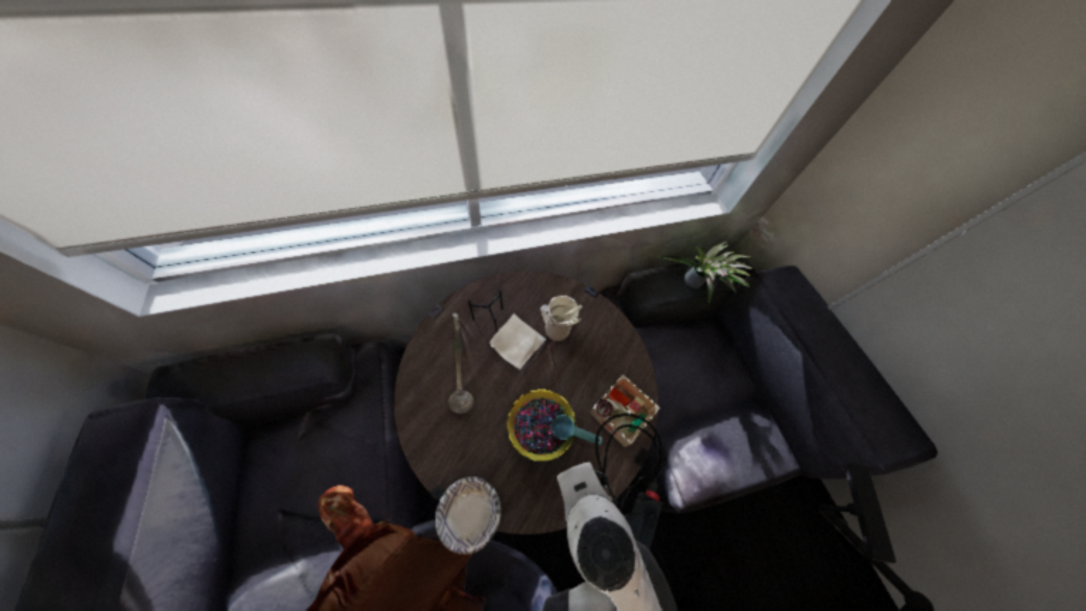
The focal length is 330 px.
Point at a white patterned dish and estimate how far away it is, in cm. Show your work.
Location: (474, 511)
Opposite edges: (435, 515), (500, 515)
Size in pixels = 500 − 435 = 65 px
Actual size ≈ 14.9 cm
Distance = focal length × actual size / size in pixels = 330 × 14.9 / 65 = 75.6 cm
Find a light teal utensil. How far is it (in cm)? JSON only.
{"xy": [559, 423], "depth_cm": 87.3}
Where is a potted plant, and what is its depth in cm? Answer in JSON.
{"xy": [709, 272], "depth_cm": 157.2}
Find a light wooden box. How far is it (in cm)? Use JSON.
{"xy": [646, 408], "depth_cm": 96.0}
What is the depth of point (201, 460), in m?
1.218
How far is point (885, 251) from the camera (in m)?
1.295
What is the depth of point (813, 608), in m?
1.582
